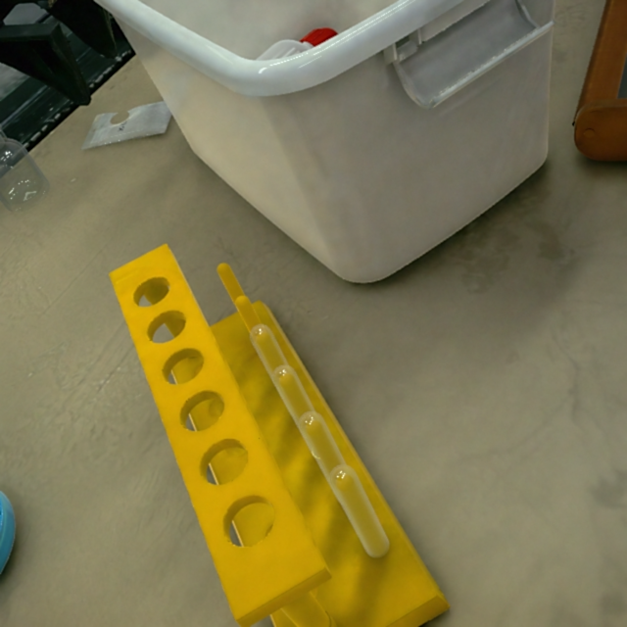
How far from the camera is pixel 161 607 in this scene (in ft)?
1.215

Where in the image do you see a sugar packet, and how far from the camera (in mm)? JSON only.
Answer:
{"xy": [124, 130], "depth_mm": 704}

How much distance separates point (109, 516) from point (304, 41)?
432 millimetres

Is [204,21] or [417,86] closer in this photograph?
[417,86]

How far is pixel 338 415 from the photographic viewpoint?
41.8 cm

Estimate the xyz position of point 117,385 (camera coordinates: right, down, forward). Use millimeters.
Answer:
(-135, 49, 485)

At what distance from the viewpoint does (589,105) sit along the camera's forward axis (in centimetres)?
47.3

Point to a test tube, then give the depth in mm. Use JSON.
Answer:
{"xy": [371, 535], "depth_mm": 324}

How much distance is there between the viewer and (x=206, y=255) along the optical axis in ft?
1.804

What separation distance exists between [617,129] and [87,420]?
40.3cm

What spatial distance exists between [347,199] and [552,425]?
17.0cm

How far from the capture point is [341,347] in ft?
1.482

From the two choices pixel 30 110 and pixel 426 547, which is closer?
pixel 426 547

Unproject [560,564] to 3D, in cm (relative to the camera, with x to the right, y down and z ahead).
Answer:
(11.5, 11.7, 33.0)

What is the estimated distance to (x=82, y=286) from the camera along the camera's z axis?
567 mm

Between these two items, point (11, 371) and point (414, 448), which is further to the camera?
point (11, 371)

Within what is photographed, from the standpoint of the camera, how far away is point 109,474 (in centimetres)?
43.7

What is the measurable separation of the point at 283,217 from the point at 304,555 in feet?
0.924

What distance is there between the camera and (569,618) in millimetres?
314
